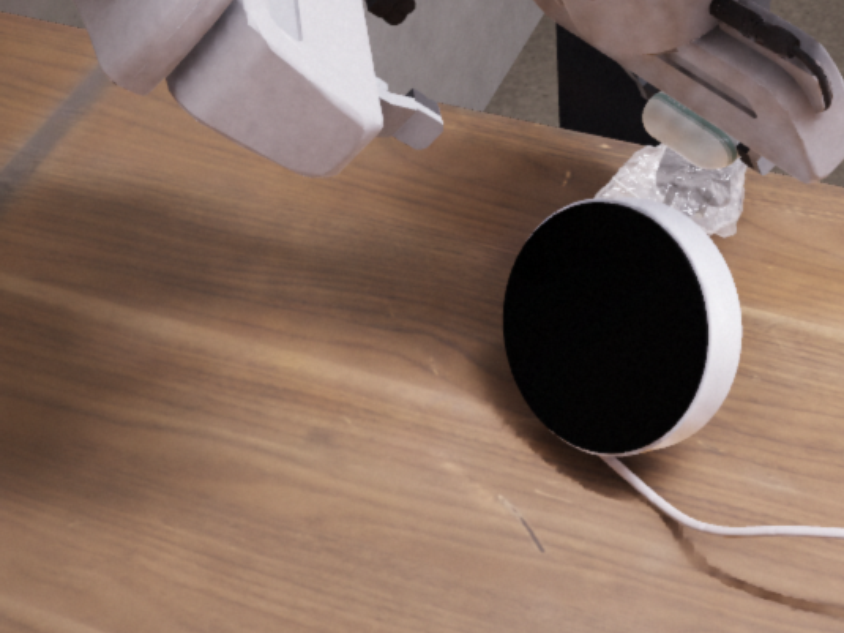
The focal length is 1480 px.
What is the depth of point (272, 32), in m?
0.543
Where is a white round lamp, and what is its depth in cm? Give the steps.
Location: (584, 355)
Endpoints: (622, 197), (622, 455)
Apparent span = 455 - 197 = 258 px
Real span: about 11.9 cm
Depth = focal length * real span / apparent span = 1480 * 11.9 / 258 = 68.3 cm
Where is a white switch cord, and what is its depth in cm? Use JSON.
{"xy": [675, 516], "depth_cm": 67.9}
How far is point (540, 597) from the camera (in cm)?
66.1
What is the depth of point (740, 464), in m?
0.708
